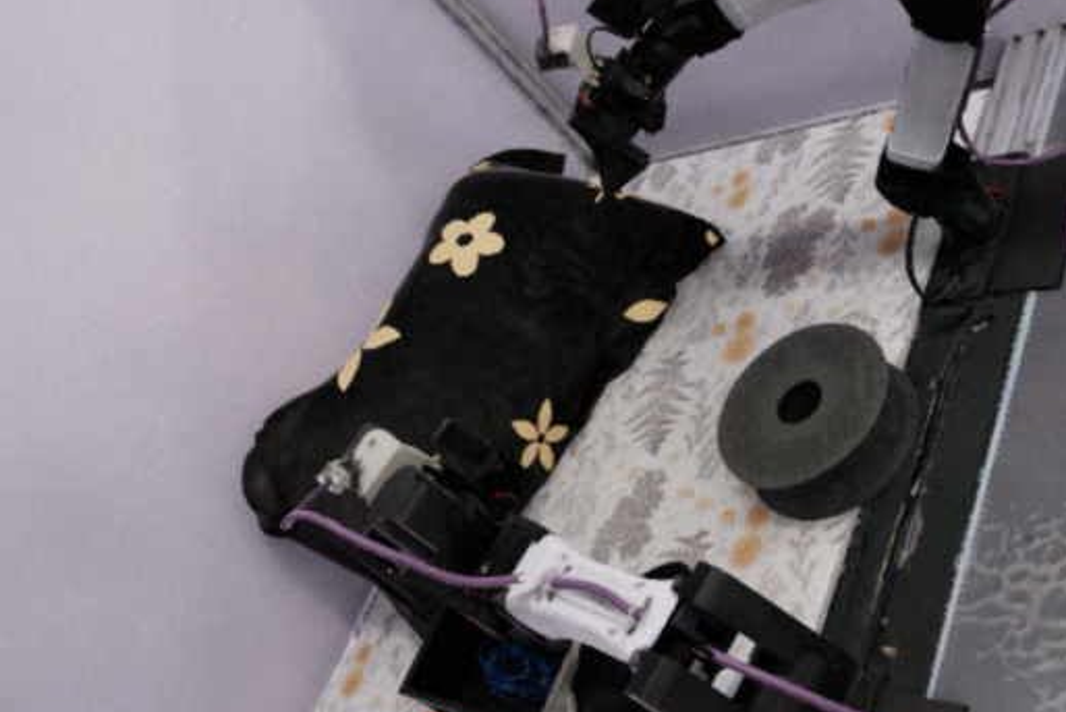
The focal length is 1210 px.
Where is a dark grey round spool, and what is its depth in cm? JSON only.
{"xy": [830, 416], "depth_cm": 120.4}
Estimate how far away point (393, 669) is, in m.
1.514
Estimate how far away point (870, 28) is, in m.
1.576
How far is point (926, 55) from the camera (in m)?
1.105
